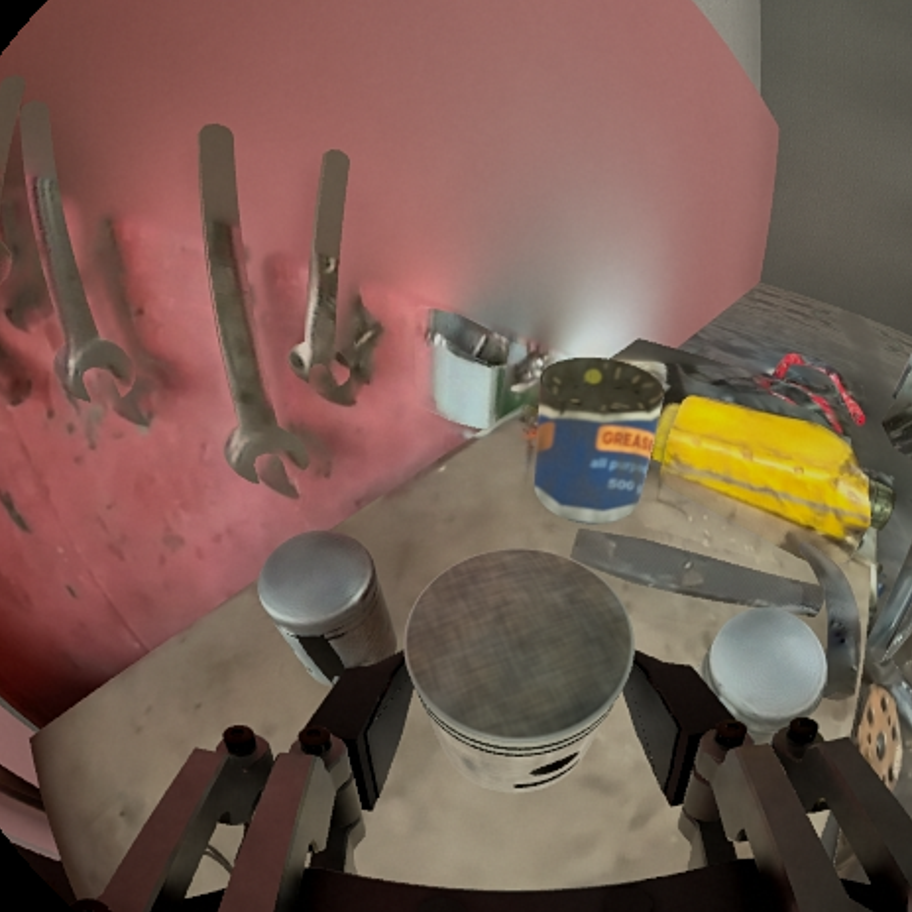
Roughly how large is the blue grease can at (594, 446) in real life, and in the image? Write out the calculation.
Physical size ≈ 12.5 cm
Edge pixels: (585, 522), (605, 358)
Size in the image = √((605 - 585)² + (522 - 358)²) = 165 px
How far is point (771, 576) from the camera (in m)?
0.23
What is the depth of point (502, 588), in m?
0.11
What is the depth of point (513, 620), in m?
0.10
